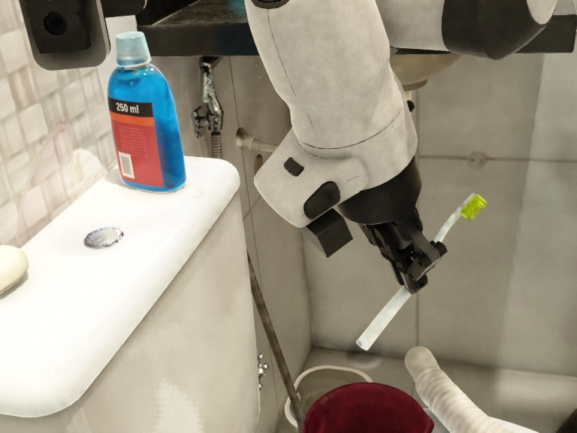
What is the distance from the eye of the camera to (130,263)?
601mm

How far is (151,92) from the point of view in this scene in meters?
0.666

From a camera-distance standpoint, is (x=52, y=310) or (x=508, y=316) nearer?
(x=52, y=310)

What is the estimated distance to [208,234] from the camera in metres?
0.707

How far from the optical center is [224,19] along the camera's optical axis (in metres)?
0.815

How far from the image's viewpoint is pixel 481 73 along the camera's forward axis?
1230mm

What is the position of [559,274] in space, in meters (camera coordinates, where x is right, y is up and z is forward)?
(0.525, -0.111, 1.364)

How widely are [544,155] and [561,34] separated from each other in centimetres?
59.7

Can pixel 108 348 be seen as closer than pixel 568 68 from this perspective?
Yes

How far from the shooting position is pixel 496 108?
125.1cm

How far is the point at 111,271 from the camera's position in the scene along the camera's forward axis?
59.2 centimetres

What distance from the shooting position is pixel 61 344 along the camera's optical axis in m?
0.509

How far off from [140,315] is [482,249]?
0.960 meters

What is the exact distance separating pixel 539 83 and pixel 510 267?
1.233ft

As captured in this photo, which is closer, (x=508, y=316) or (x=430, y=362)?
(x=430, y=362)

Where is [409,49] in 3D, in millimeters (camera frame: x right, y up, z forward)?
(129, 178, 752)

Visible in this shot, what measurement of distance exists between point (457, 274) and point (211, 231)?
2.754 ft
